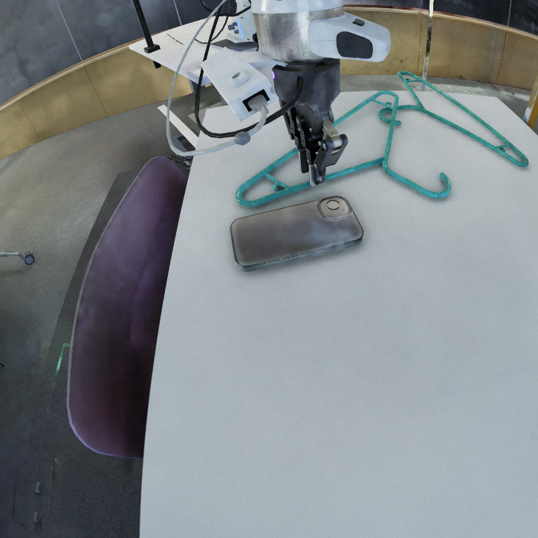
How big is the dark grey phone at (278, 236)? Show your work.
Real size ≈ 15.2 cm
Edges: (232, 247), (357, 218)
Size in pixels = √((357 - 232)² + (247 - 218)²) = 128 px
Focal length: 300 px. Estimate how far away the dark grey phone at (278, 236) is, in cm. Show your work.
Distance = focal length × real size / size in pixels = 300 × 15.2 / 128 = 35.6 cm
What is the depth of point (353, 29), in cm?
19.1
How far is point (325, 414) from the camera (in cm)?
22.3
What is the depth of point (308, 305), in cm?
29.2
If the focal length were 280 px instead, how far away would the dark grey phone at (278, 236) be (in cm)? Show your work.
Distance = focal length × real size / size in pixels = 280 × 15.2 / 128 = 33.2 cm
